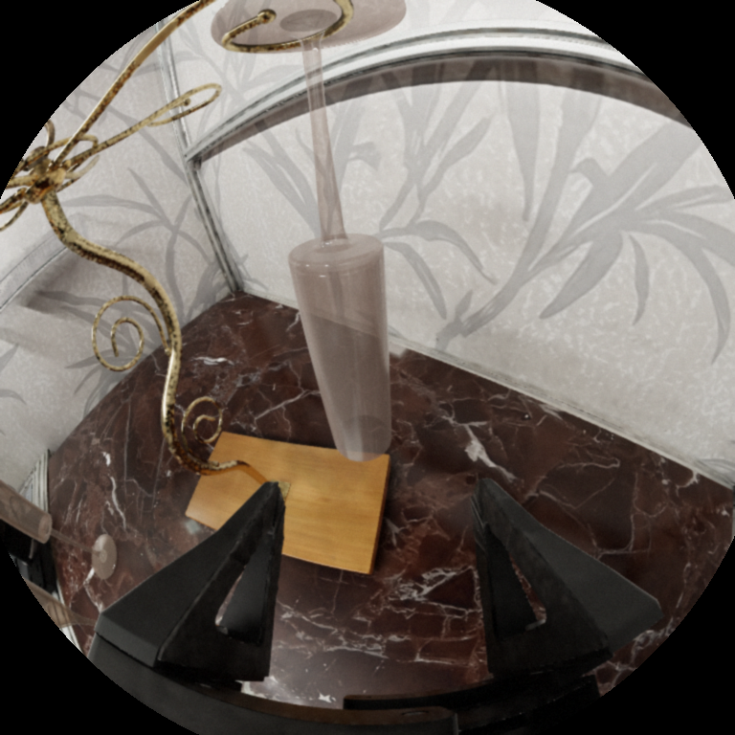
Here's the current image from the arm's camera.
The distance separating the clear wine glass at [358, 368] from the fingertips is 60 millimetres.
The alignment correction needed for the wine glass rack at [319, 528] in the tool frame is 47 millimetres left and 142 millimetres down.
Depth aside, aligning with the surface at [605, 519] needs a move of 239 millimetres right and 134 millimetres down.
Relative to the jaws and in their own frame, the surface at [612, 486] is 264 millimetres right, 121 millimetres down and 55 millimetres forward.
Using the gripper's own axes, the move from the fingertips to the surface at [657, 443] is 402 millimetres right, 111 millimetres down and 89 millimetres forward.
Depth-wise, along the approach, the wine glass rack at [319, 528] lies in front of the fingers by 65 millimetres.
